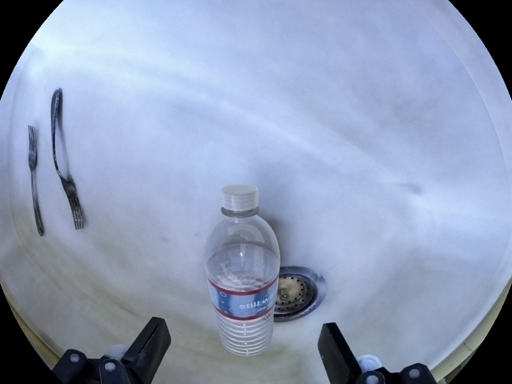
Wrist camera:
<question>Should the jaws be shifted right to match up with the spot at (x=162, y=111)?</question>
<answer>no</answer>
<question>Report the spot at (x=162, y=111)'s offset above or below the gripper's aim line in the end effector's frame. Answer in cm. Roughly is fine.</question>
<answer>up 15 cm</answer>
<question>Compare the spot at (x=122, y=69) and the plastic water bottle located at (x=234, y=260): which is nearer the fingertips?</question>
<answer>the plastic water bottle located at (x=234, y=260)</answer>
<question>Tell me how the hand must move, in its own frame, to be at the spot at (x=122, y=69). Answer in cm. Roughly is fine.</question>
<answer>left 12 cm, up 19 cm and forward 4 cm</answer>
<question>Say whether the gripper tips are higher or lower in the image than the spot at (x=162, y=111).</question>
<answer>lower</answer>
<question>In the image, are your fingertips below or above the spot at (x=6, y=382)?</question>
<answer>above</answer>
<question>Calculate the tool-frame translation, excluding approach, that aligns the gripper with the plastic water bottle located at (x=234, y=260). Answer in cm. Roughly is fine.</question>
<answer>left 1 cm and up 3 cm</answer>
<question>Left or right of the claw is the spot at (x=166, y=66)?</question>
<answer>left</answer>
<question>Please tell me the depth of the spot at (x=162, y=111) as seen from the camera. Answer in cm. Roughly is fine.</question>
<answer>about 15 cm</answer>
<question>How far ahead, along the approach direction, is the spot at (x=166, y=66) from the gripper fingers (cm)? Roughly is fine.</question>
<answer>about 3 cm</answer>
